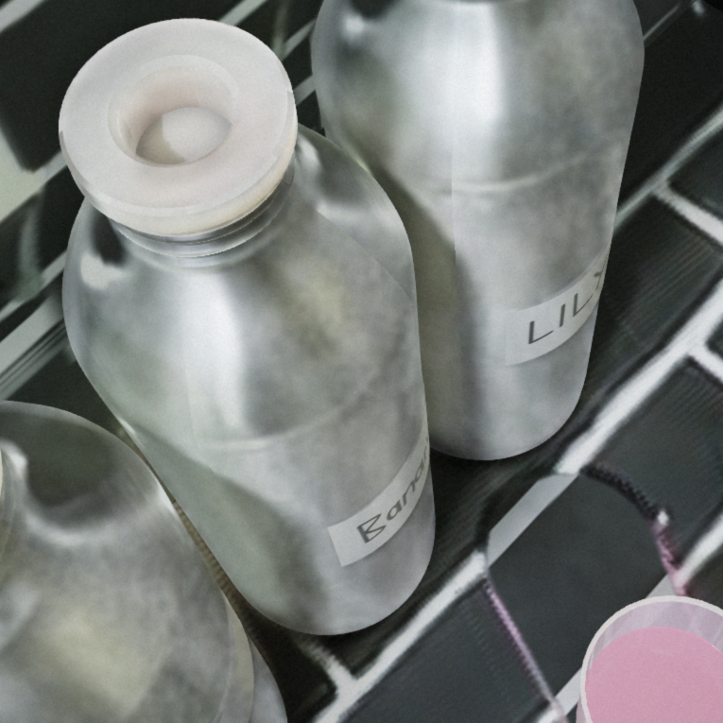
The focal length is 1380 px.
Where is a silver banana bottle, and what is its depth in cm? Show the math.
Pixel: (316, 447)
Edges: (135, 444), (419, 344)
Span in pixels = √((419 - 135)² + (444 - 344)²) = 301 px
Real span ≈ 5.4 cm
Distance from the camera = focal length × real span / span in pixels = 1380 × 5.4 / 301 = 24.8 cm
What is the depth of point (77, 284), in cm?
22.9
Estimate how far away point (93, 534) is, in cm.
20.1
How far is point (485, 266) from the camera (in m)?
0.278
